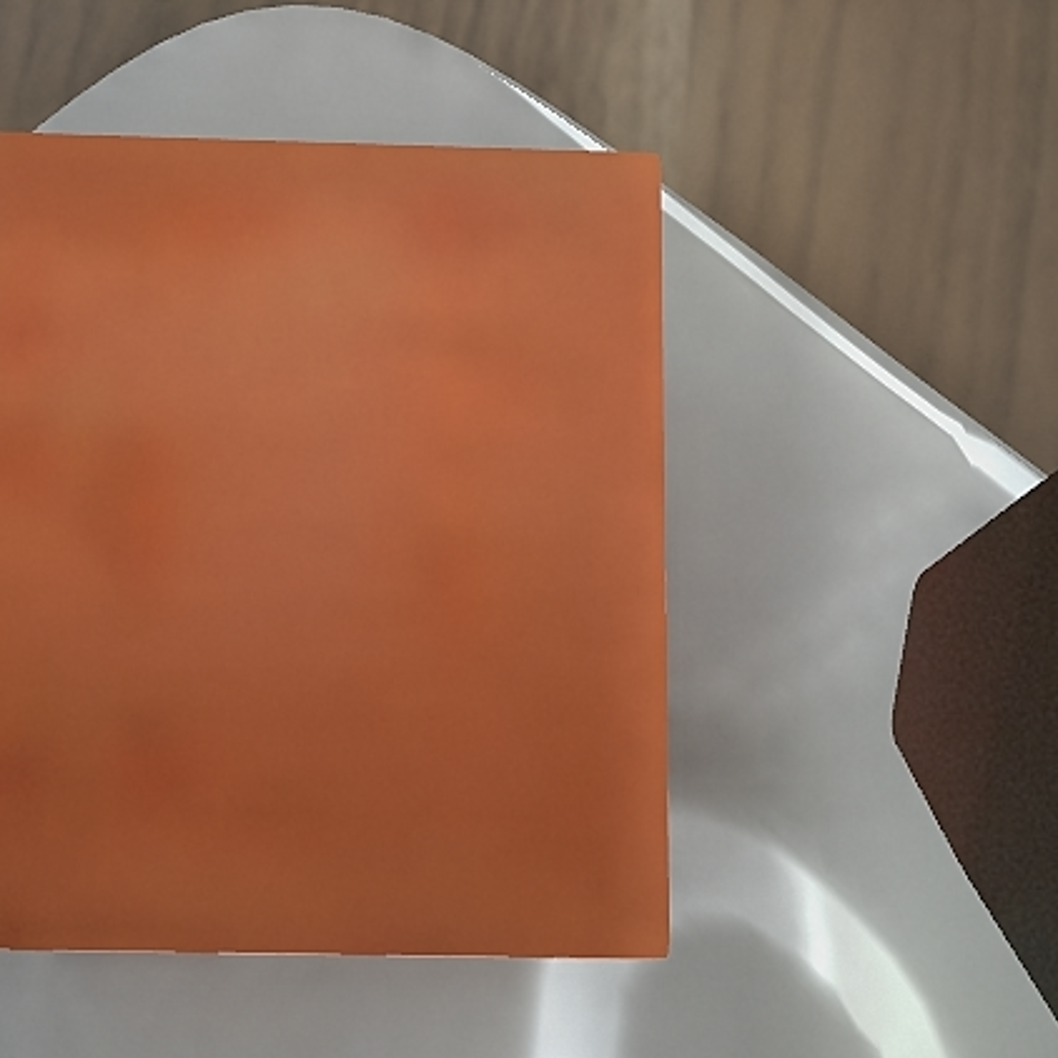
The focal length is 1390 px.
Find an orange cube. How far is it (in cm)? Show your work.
Pixel: (141, 472)
Endpoints: (234, 954), (246, 140)
Apparent size = √((246 − 234)² + (954 − 140)²) = 814 px
Physical size ≈ 5.3 cm
Depth = focal length × physical size ÷ apparent size = 1390 × 5.3 ÷ 814 = 9.1 cm
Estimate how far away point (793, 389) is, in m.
0.15
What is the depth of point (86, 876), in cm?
8.6
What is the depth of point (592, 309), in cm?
9.3
